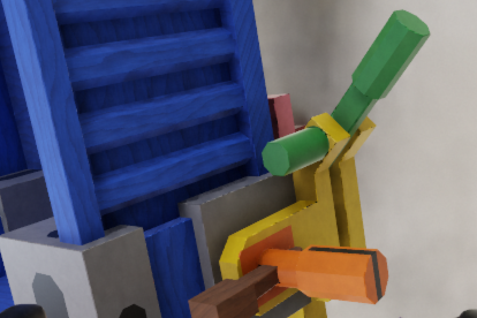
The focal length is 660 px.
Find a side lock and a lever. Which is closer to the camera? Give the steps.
Side lock: pixel (347, 278), depth ≈ 24.2 cm
Lever: pixel (380, 61), depth ≈ 26.6 cm
Depths: 24.2 < 26.6
Closer to the camera: side lock
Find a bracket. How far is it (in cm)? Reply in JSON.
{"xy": [316, 220], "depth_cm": 29.7}
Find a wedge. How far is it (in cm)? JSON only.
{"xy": [239, 296], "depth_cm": 23.8}
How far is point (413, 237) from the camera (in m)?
0.402
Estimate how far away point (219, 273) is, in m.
0.268
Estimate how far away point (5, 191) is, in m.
0.370
